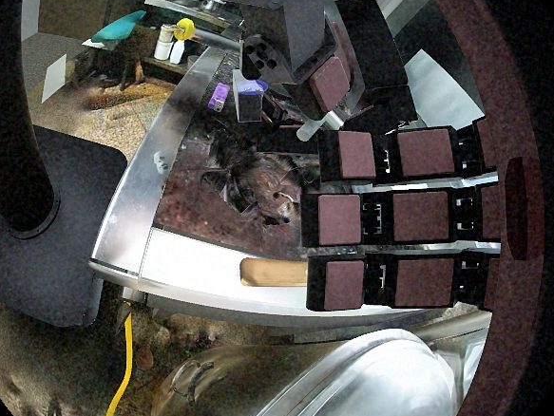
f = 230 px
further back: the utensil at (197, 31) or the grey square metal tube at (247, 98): the utensil
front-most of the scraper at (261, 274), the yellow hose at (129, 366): the scraper
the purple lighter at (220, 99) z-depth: 33.5 centimetres
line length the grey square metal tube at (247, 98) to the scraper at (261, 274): 16.3 centimetres
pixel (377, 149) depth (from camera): 11.8 centimetres
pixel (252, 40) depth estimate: 7.2 centimetres
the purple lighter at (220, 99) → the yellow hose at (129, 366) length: 80.4 centimetres
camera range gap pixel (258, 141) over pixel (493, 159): 10.7 centimetres
